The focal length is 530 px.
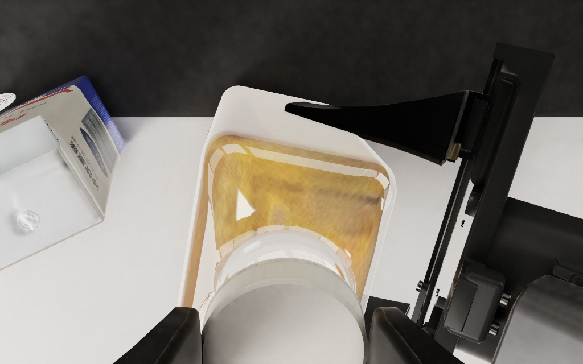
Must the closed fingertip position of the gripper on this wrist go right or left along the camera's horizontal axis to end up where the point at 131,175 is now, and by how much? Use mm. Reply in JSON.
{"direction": "left", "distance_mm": 80}

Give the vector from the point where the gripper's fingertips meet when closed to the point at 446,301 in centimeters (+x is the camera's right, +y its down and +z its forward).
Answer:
(5.5, 0.2, 5.5)

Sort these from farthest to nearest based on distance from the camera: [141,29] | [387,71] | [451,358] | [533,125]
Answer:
[533,125] > [387,71] > [141,29] > [451,358]

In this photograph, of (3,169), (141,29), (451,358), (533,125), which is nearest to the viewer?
(451,358)

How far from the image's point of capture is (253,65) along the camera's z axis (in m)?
0.267

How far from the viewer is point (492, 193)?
0.576 ft

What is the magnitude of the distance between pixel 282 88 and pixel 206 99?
1.55 inches

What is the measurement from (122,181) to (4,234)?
106 millimetres

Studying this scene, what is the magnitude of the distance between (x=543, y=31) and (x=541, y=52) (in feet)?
0.462

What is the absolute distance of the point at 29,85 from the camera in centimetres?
24.8

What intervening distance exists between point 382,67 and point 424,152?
0.369 ft

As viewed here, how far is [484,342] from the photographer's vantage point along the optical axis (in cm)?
18.0

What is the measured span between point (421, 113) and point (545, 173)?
18.2cm

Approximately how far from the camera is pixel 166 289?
29.4 centimetres

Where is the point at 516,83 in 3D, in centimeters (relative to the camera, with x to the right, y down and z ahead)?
(7.8, -3.4, 18.4)

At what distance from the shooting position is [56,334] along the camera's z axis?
0.288 metres

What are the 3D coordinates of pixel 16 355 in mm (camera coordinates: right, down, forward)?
(-149, 94, 287)

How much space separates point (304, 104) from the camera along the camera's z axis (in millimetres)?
220

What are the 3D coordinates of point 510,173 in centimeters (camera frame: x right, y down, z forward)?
(7.2, -0.3, 17.5)

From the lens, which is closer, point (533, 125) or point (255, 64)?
point (255, 64)

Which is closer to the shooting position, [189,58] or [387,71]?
[189,58]

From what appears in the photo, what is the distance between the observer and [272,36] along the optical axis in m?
0.265

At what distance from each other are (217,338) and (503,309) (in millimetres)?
100

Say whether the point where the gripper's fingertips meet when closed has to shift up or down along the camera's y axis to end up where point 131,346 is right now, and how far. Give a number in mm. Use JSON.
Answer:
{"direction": "down", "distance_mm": 55}

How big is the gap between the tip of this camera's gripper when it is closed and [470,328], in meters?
0.074

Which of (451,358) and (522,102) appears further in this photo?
(522,102)

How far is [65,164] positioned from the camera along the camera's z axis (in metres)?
0.164
